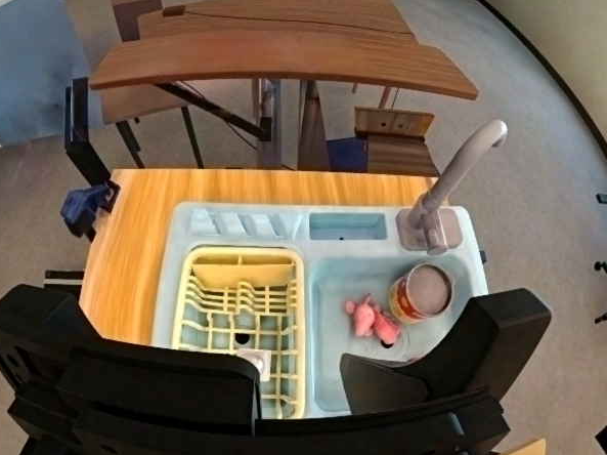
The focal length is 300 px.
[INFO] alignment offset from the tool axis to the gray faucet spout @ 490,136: Right by 19 cm, then up by 11 cm
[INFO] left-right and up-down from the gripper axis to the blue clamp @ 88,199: Left by 27 cm, then up by 1 cm
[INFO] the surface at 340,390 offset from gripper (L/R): Right by 7 cm
